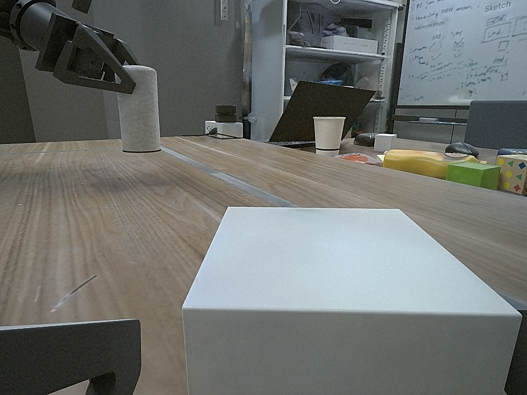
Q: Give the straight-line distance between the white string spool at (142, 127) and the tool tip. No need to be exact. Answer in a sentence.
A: From the fingertips, the distance to the white string spool at (142, 127) comes to 0.38 m.
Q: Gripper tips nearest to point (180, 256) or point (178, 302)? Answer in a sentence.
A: Of point (180, 256) and point (178, 302), the manipulator's fingertips sit nearer to point (178, 302).
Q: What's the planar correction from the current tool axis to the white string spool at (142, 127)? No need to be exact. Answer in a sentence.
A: The gripper should go 0.16 m to the left and 0.11 m up.
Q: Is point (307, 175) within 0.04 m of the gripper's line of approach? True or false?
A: False
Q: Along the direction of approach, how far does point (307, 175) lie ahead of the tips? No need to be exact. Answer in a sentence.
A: Looking down the gripper's axis, the fingertips are behind point (307, 175) by 0.41 m.
